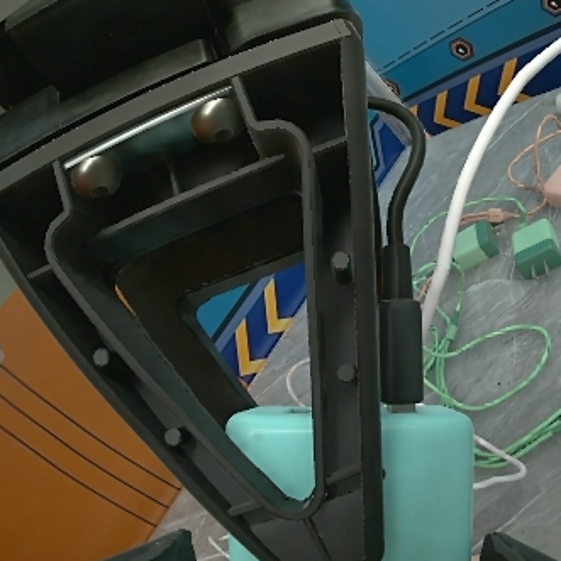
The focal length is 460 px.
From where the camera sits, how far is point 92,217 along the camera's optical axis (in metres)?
0.065

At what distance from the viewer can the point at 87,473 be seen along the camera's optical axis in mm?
592

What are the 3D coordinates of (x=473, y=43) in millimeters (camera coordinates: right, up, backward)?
(312, 396, -639)

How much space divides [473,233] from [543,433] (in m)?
0.239

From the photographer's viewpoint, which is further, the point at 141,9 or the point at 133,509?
the point at 133,509

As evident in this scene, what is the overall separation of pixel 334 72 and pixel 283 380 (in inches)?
22.37

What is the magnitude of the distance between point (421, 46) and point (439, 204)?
336mm

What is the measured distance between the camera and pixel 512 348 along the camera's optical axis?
1.112 ft

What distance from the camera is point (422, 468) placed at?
0.205ft

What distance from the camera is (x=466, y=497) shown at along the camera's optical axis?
6.1cm

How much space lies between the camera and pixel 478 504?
0.270 meters

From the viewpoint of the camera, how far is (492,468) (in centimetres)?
27.7

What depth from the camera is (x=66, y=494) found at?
1.883 ft

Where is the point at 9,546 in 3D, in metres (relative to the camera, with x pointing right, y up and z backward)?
(-0.414, -0.391, -0.521)

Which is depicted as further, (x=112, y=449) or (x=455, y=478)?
(x=112, y=449)

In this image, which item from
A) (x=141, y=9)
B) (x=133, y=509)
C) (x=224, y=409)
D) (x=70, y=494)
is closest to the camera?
(x=141, y=9)

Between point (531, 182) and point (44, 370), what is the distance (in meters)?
0.673
